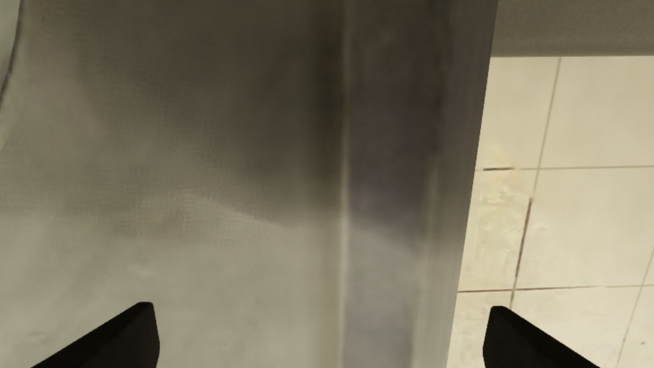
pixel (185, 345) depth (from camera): 17 cm
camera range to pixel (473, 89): 12 cm
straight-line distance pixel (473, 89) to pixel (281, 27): 5 cm
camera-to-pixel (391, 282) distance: 15 cm
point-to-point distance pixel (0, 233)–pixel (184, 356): 7 cm
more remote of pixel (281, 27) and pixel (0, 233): pixel (0, 233)
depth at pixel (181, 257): 16 cm
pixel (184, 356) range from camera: 17 cm
